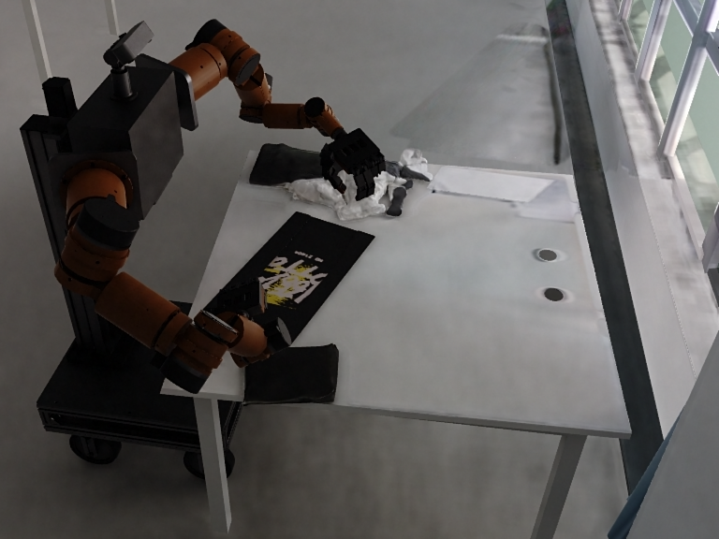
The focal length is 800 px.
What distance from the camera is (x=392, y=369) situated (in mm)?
2193

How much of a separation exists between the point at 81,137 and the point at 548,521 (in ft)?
5.534

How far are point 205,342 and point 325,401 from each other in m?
0.504

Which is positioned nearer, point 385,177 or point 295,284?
point 295,284

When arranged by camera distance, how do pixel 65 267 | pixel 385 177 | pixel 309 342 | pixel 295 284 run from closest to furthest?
pixel 65 267 → pixel 309 342 → pixel 295 284 → pixel 385 177

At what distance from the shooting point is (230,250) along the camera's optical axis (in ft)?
8.437

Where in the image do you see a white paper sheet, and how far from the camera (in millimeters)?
(478, 181), 2930 millimeters

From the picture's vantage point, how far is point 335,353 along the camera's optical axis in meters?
2.195

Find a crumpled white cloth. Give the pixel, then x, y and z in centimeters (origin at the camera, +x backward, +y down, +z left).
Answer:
[411,159], at (-294.6, -40.5, -19.1)

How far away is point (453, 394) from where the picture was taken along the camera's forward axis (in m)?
2.130

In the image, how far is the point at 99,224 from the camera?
1636 millimetres

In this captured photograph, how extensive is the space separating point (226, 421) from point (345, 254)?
2.108 ft

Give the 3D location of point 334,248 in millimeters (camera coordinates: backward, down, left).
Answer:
(-2590, -68, 80)

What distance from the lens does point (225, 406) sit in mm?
2507

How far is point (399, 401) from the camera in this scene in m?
2.103

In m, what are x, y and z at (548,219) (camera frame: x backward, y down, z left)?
(-2.762, -0.173, -0.651)

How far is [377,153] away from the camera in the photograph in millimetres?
2501

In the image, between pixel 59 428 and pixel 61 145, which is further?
pixel 59 428

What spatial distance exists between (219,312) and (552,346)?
3.089 ft
